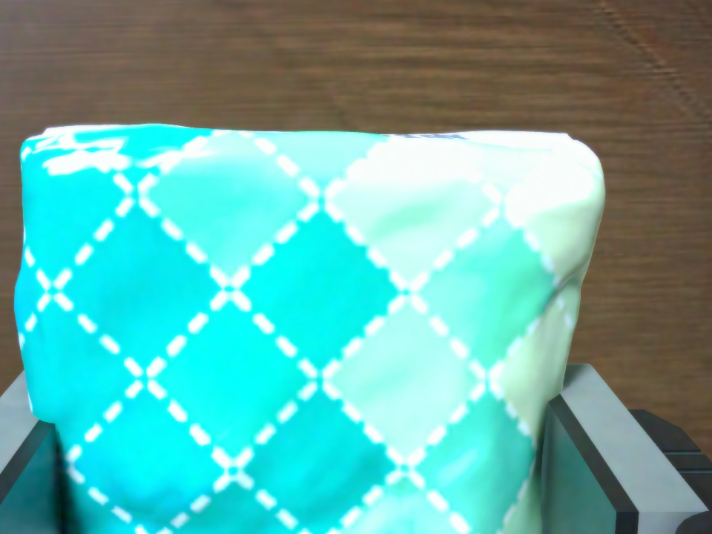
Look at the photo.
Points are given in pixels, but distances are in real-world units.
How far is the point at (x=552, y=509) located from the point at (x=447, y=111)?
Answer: 9.7 cm
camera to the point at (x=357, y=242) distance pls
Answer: 9.0 cm
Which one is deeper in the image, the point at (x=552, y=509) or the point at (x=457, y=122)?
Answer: the point at (x=457, y=122)
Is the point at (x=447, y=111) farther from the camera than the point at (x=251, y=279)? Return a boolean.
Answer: true
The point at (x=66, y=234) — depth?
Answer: 8.9 cm
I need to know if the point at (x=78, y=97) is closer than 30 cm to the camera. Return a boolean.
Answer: true
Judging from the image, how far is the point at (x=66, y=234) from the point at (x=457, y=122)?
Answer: 10.3 cm
